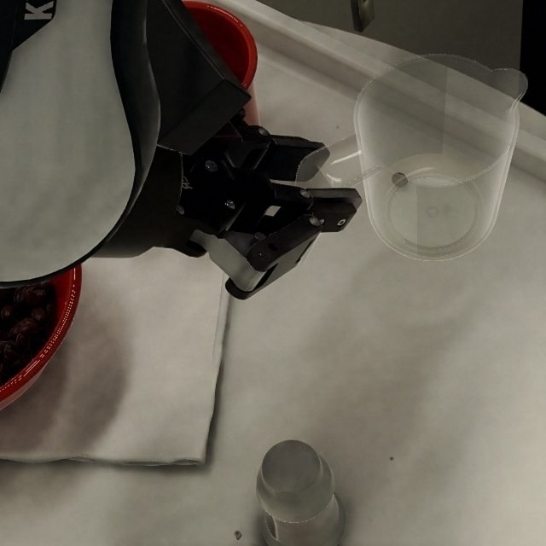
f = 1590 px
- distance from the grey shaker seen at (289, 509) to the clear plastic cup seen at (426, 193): 167 mm
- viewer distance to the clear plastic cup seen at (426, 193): 772 mm
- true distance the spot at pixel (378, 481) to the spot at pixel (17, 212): 397 mm
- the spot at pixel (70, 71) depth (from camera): 462 mm
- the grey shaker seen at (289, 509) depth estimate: 766 mm
